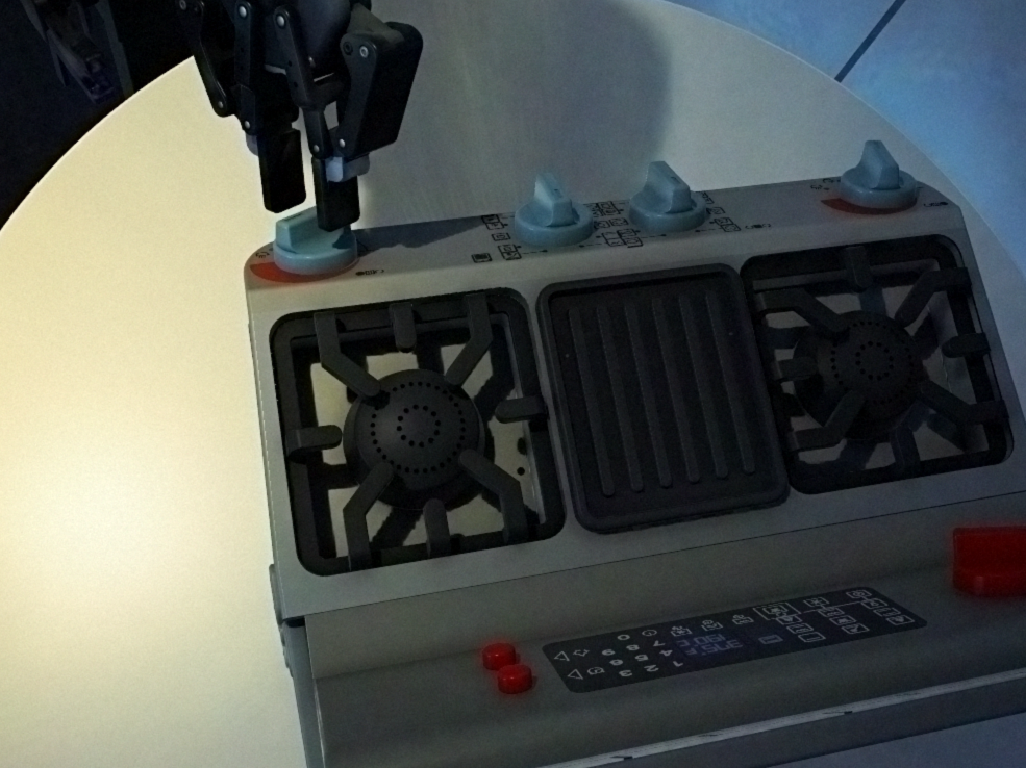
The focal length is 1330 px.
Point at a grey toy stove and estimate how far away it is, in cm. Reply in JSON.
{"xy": [457, 417], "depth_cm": 62.1}
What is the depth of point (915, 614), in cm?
57.8
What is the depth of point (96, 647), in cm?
90.2
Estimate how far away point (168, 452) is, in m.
0.950
